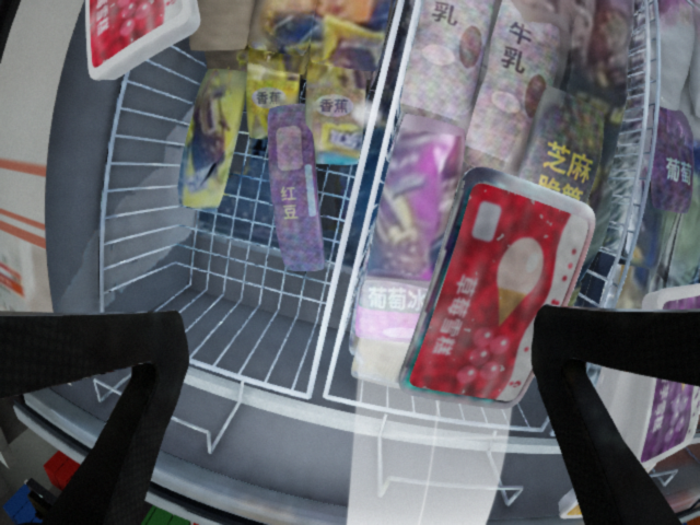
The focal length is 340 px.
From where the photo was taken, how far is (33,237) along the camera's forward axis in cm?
15.0

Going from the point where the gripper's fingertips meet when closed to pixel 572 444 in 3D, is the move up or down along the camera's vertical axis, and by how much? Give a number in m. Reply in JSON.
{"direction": "down", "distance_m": 0.019}

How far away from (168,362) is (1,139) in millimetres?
240

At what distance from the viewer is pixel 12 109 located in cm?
12.8

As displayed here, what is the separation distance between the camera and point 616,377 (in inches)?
5.00

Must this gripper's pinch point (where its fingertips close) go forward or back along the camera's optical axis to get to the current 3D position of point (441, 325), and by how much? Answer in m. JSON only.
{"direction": "forward", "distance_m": 0.055}

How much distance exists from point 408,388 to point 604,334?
0.101 metres

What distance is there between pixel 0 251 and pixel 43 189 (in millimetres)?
88

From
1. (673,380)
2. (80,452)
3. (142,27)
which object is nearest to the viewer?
(673,380)

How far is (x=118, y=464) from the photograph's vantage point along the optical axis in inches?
1.65

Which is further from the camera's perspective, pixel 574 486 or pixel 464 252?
pixel 464 252

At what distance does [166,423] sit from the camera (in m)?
0.058

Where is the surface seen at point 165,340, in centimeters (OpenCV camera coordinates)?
(-3.8, 1.6, 6.1)

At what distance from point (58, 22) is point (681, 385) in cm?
41.1

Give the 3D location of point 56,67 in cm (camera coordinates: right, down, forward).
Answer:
(-17.1, -11.4, 12.1)

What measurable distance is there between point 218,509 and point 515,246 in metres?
0.290

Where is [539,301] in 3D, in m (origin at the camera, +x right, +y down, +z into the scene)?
(0.075, 0.015, 0.120)

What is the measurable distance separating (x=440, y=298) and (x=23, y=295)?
276mm

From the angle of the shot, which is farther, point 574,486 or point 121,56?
point 121,56

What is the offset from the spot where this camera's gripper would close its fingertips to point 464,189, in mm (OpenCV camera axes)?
(37, -42, 40)

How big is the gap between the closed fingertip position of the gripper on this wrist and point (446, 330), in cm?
6.6

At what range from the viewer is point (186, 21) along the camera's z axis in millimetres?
102

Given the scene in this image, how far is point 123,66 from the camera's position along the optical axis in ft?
0.364

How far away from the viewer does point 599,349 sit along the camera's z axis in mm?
46

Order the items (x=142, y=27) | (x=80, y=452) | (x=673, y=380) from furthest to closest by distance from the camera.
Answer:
(x=80, y=452)
(x=142, y=27)
(x=673, y=380)

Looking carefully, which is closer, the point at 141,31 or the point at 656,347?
the point at 656,347

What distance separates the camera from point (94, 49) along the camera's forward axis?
10.5cm
